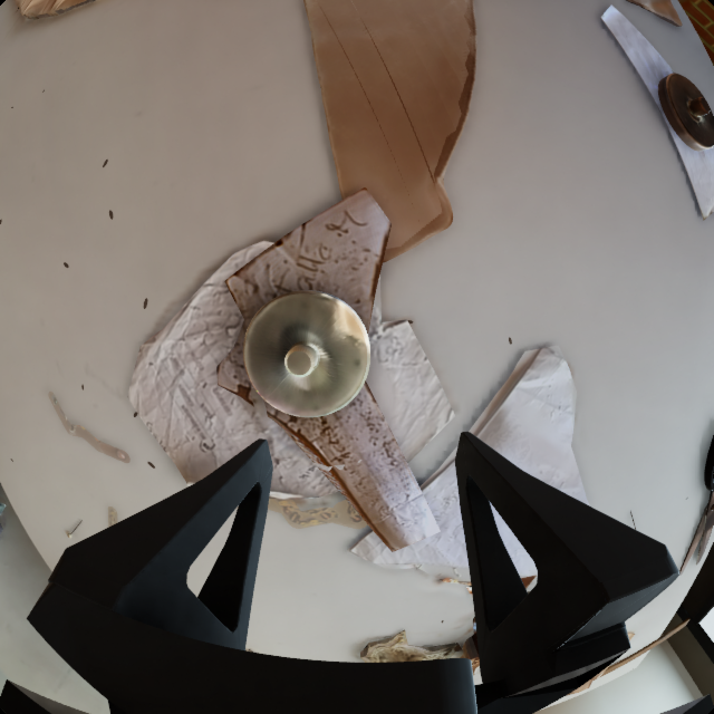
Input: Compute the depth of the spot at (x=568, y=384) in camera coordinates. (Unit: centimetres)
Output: 19.2
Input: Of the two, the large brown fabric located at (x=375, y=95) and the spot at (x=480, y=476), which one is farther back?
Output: large brown fabric located at (x=375, y=95)
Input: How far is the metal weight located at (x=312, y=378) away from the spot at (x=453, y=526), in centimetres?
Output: 14.5
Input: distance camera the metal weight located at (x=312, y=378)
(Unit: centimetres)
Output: 18.1
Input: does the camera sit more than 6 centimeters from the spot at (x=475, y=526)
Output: yes
